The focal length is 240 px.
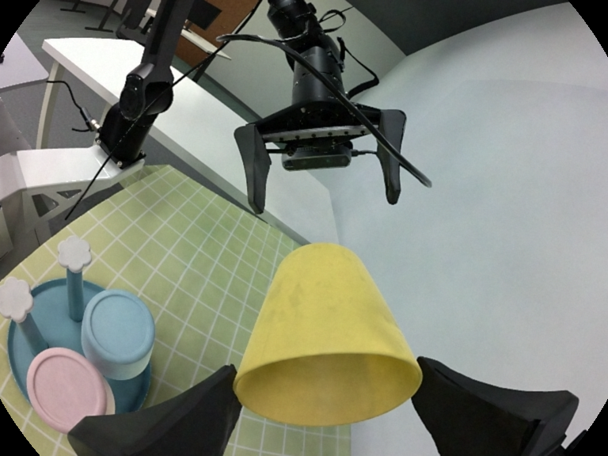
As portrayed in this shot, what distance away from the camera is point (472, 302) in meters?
0.346

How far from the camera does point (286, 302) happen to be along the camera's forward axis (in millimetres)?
90

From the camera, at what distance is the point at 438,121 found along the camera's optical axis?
89.4 cm

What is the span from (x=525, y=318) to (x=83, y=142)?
209.2 cm

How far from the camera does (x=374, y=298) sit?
0.092m

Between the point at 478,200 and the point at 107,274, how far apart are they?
2.419 ft

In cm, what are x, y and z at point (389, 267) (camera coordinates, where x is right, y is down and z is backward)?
(22.7, 10.5, -60.9)

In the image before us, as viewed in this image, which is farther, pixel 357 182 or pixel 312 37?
pixel 357 182

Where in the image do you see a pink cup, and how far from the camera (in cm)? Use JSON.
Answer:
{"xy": [79, 380], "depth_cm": 7.8}

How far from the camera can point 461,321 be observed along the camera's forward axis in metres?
0.342

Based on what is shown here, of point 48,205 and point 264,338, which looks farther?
point 48,205

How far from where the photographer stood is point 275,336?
0.074 metres

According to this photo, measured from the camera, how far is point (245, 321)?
377mm

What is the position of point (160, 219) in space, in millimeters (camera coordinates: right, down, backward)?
(-256, -15, -375)

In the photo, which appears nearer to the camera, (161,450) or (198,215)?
(161,450)

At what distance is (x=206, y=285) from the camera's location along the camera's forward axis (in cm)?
36.7

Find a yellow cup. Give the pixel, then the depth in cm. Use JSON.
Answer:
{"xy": [324, 357], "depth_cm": 13.0}

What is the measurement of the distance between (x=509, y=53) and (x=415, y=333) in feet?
4.513

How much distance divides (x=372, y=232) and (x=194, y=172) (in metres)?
1.566
